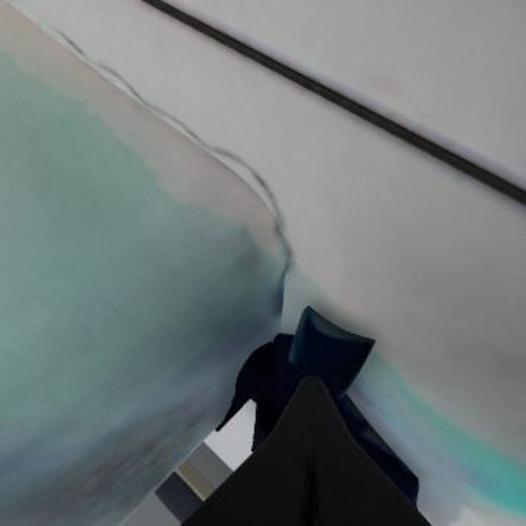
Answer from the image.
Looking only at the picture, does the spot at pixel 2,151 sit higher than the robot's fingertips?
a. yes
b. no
a
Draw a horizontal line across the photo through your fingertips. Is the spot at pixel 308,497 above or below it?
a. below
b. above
a
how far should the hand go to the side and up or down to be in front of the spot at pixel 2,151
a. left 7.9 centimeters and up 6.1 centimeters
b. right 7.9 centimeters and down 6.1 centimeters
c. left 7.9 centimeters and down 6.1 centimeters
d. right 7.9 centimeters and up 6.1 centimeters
a
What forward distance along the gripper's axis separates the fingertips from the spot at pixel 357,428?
2.5 centimeters
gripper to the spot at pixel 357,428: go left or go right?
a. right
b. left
a
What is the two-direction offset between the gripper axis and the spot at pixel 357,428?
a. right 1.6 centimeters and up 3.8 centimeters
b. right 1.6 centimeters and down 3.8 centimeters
b
